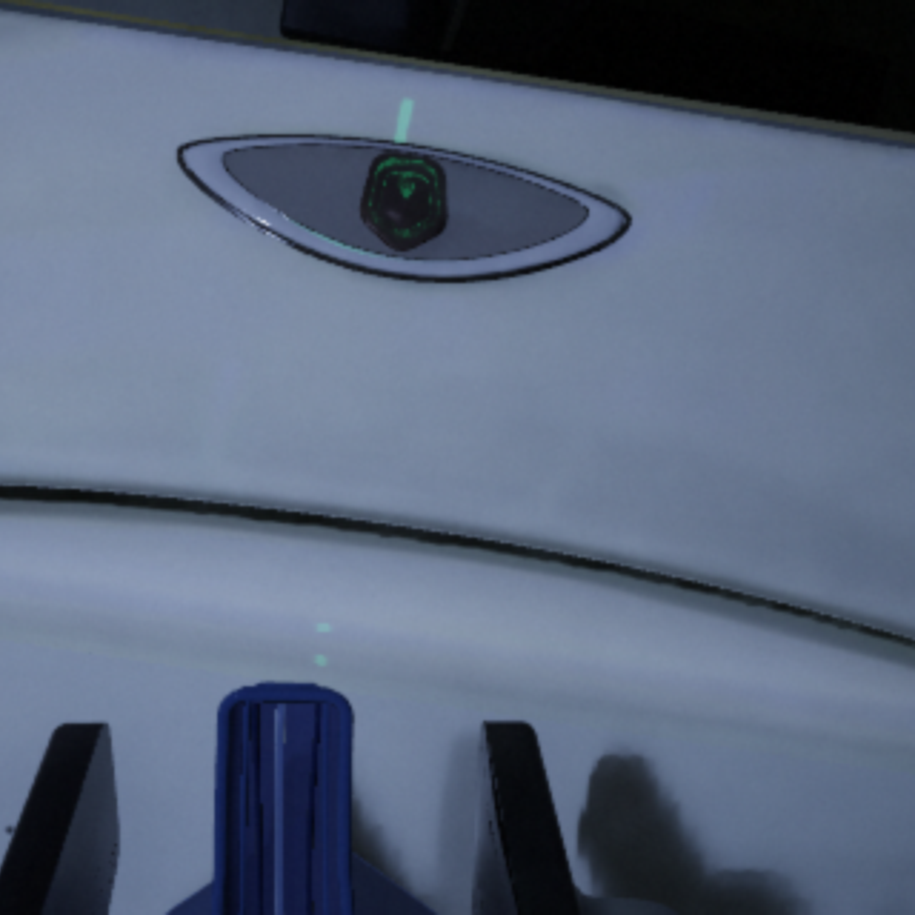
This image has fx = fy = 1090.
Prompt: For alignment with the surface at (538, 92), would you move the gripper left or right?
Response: right

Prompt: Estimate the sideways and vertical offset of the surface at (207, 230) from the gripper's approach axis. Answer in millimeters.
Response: left by 22 mm; up by 47 mm

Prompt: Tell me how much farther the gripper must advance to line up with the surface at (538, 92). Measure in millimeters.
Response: approx. 158 mm

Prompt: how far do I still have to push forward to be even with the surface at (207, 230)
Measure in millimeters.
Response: approx. 114 mm

